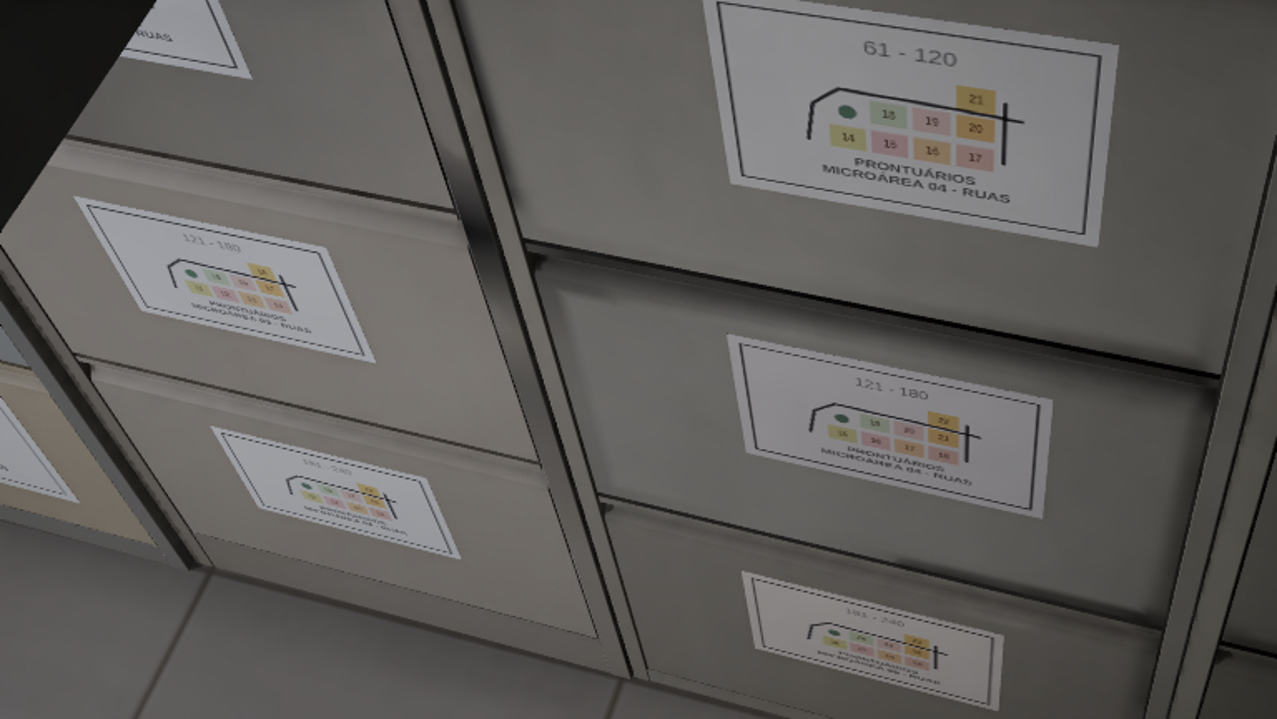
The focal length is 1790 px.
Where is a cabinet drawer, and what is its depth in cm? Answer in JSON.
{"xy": [724, 631], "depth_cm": 154.8}
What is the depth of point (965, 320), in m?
1.069
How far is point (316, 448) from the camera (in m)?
1.517
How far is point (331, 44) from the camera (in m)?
1.053
